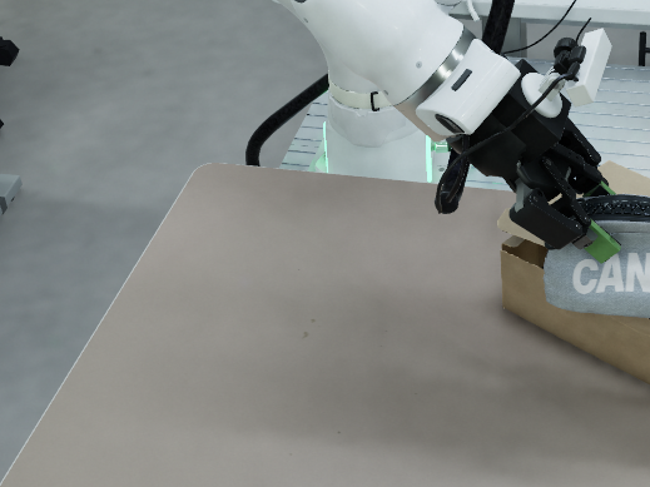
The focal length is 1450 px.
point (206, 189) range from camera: 1.76 meters
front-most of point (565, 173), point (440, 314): point (565, 173)
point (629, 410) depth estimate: 1.40 meters
